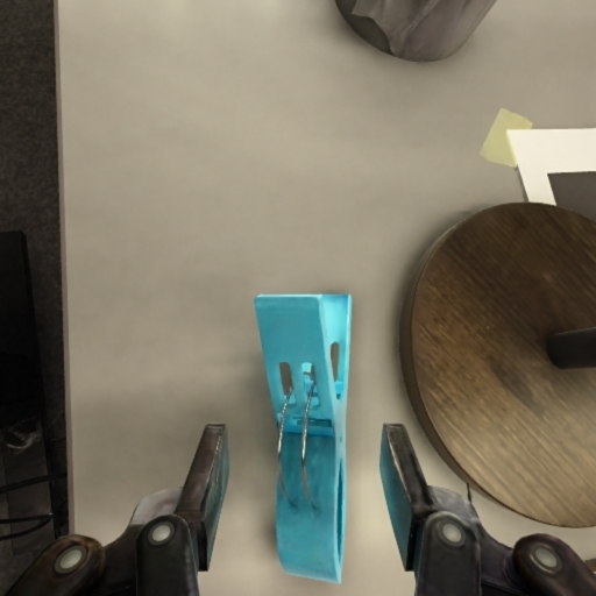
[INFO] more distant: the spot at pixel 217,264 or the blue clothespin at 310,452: the spot at pixel 217,264
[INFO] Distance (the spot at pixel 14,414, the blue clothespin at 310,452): 32.5 inches
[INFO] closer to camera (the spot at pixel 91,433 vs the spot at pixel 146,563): the spot at pixel 146,563
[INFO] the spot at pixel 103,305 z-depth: 7.2 inches
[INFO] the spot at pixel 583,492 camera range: 7.6 inches
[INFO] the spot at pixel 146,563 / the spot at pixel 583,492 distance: 8.1 inches
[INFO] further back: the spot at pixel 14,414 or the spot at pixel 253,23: the spot at pixel 14,414
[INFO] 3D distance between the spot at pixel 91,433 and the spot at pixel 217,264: 3.7 inches
